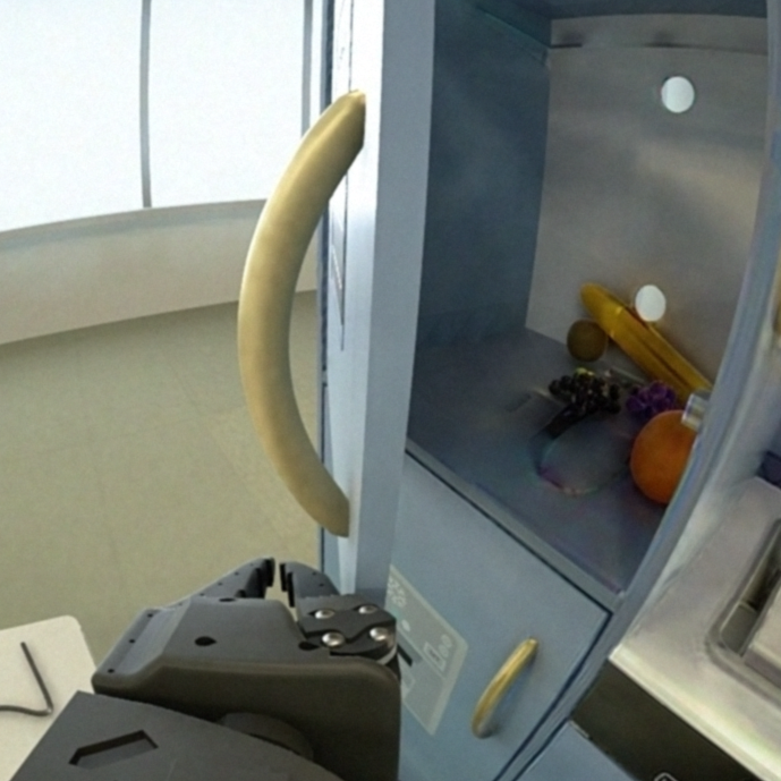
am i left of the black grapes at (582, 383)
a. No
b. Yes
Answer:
b. Yes
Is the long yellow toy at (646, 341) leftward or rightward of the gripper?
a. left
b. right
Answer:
b. right
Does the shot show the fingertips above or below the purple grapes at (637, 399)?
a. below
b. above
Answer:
a. below
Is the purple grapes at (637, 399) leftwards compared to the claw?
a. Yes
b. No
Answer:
b. No
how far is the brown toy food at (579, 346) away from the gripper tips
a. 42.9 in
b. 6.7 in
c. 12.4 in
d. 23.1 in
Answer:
c. 12.4 in
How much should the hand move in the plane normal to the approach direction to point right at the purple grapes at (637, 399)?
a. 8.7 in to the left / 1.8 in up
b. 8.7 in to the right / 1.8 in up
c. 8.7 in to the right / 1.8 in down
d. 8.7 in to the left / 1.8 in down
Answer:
b. 8.7 in to the right / 1.8 in up
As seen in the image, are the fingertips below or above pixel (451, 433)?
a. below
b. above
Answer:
a. below
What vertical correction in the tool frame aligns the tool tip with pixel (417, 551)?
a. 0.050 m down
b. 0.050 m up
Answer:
a. 0.050 m down
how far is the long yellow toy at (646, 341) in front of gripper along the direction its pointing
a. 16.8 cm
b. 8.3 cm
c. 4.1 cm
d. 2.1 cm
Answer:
a. 16.8 cm
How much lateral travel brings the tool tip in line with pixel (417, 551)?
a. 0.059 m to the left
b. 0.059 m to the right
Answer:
b. 0.059 m to the right
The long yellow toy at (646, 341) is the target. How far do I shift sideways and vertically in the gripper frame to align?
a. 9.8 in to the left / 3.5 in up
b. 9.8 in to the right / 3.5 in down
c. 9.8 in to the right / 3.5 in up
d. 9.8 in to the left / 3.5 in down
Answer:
c. 9.8 in to the right / 3.5 in up
